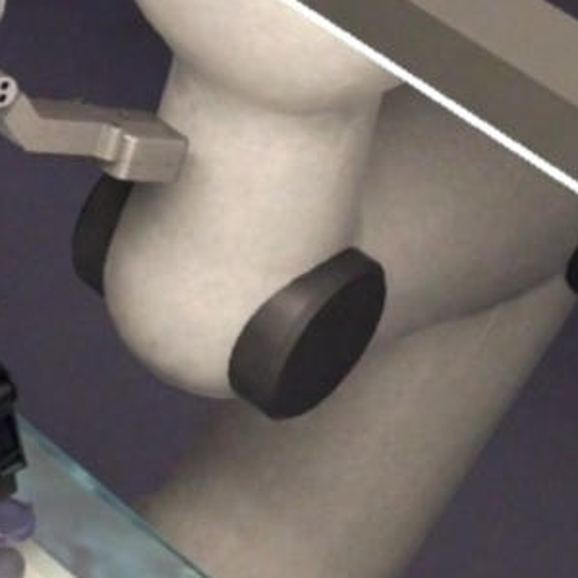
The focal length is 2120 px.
Give me the range from the camera to pixel x=331, y=302. Answer in mm.
That's 1127 mm.
Give me the range from the camera to pixel x=433, y=381. Answer in mm.
That's 1395 mm.
Give me the range from the camera to pixel x=6, y=432. Answer in mm.
That's 1032 mm.
Give me the range from the camera to pixel x=495, y=227. Answer in mm.
That's 1285 mm.
Give me the range from the camera to pixel x=561, y=51. Answer in mm.
That's 574 mm.
Give me the range from the camera to pixel x=414, y=406. Answer in mm.
That's 1396 mm.
What is the depth value of pixel x=261, y=345 in mm?
Around 1122 mm.
